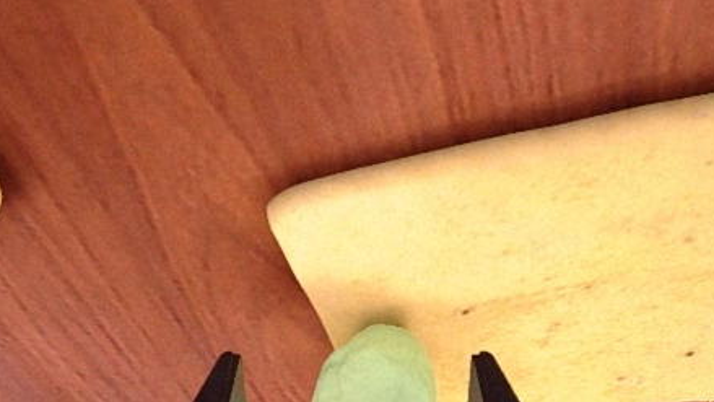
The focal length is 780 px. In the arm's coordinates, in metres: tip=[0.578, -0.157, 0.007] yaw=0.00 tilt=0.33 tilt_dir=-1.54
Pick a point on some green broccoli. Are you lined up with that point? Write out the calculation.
Green broccoli: at (396, 393)
Going straight down, the gripper lands at: (355, 121)
Offset right in the picture ≈ 0.009 m
Offset up in the picture ≈ -0.046 m
Picture right, in the arm's axes = (cos(yaw), sin(yaw)) = (cos(0.00), sin(0.00)) = (1.000, 0.000)
Picture up, in the arm's axes = (-sin(yaw), cos(yaw)) = (0.000, 1.000)
Move = offset right * picture right + offset up * picture up = 0.009 * (1.000, 0.000) + (-0.046) * (0.000, 1.000) = (0.009, -0.046) m
Goal = tip + move = (0.578, -0.157) + (0.009, -0.046) = (0.587, -0.203) m
Distance to move = sqrt(0.009^2 + (-0.046)^2) = 0.047 m
Lined up (within 0.02 m)? 0.047 >= 0.02, so no
